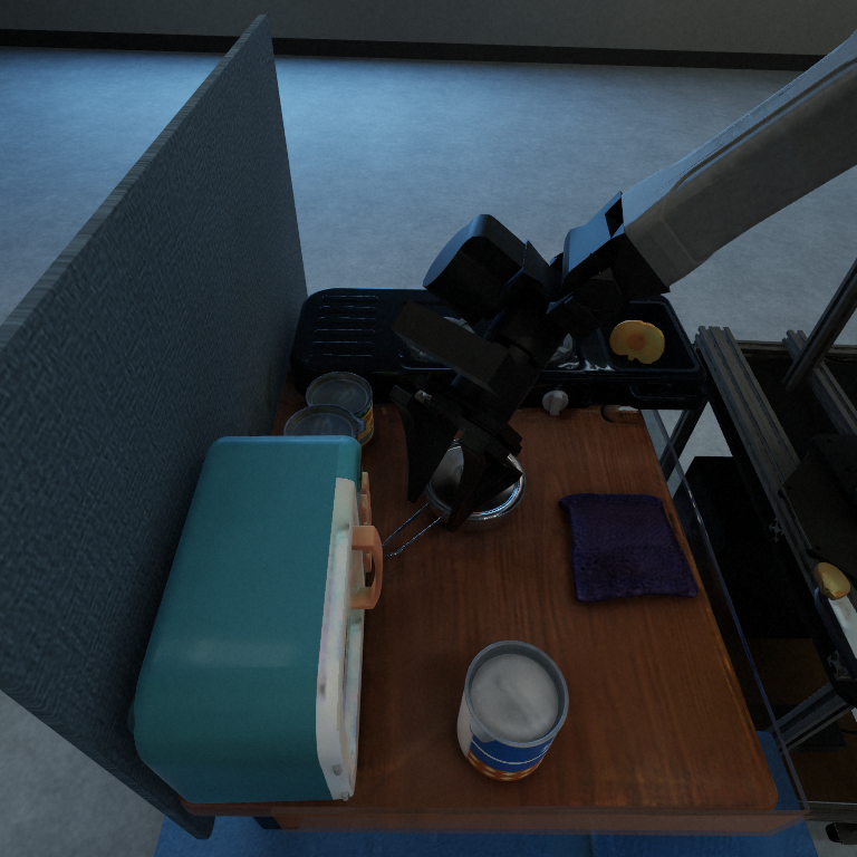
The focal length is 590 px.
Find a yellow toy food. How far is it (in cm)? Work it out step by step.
Position in the image: (628, 337)
Endpoints: (611, 332), (663, 349)
Size in the image = √((663 - 611)² + (349 - 332)²) = 55 px
True size ≈ 6.3 cm
Depth = focal length · true size / size in the image = 590 · 6.3 / 55 = 67.6 cm
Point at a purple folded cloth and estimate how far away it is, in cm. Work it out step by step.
Position in the image: (613, 549)
Endpoints: (571, 548), (679, 543)
Size in the image = √((679 - 571)² + (548 - 543)²) = 108 px
True size ≈ 10.4 cm
Depth = focal length · true size / size in the image = 590 · 10.4 / 108 = 56.8 cm
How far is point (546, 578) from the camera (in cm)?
51.6
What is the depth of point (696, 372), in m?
0.652
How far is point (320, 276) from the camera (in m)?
2.123
